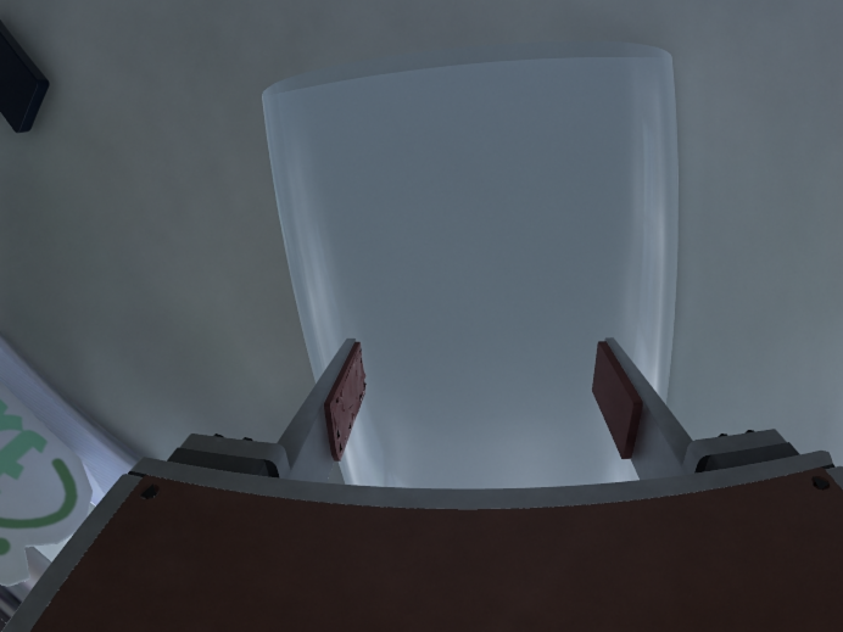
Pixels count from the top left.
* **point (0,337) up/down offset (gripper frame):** 1 inch down
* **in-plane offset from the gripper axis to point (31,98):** 10 inches to the left; 5 inches up
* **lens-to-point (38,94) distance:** 7 inches
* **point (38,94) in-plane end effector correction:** 10 inches to the left; 5 inches up
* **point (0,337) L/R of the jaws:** Left
